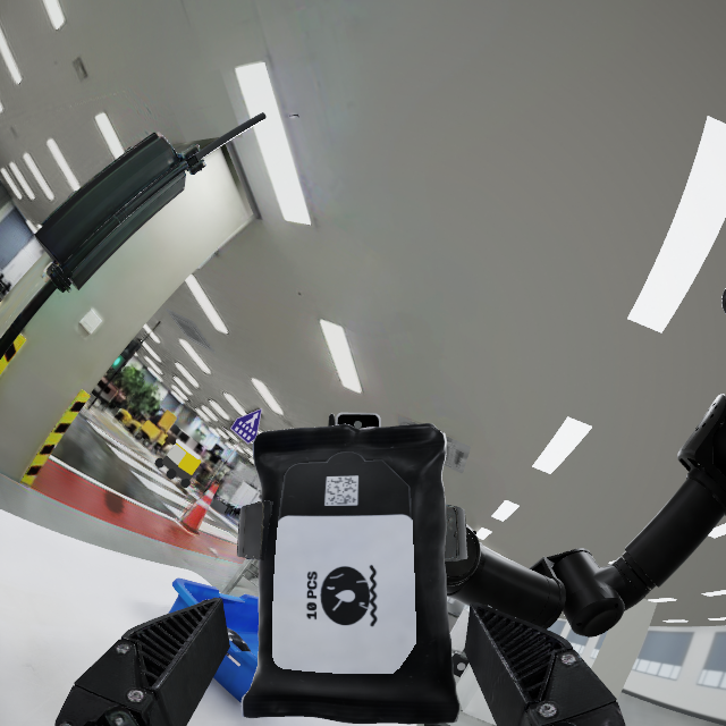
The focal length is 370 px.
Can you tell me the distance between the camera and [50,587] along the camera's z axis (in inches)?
10.44

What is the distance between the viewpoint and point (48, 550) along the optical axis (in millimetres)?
328

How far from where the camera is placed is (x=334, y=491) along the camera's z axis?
0.480 ft

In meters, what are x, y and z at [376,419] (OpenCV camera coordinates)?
(0.012, 0.052, 0.342)

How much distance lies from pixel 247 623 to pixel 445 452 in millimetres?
655

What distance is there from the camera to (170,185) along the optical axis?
1421mm

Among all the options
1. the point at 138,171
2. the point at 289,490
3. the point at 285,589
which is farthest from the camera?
the point at 138,171

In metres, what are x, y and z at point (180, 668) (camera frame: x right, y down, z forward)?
(-0.056, 0.093, 0.077)

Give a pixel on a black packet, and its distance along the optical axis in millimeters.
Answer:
[364,580], 123 millimeters

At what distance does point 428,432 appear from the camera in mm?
162

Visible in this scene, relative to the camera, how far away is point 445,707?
0.101m

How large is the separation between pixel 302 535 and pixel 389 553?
0.035 metres

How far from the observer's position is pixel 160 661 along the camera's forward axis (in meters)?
0.077

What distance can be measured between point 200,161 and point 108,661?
179.1 centimetres

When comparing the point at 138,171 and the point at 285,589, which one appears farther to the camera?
the point at 138,171

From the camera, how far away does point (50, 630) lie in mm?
202

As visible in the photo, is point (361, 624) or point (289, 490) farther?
point (289, 490)

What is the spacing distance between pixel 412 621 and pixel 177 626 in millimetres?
85
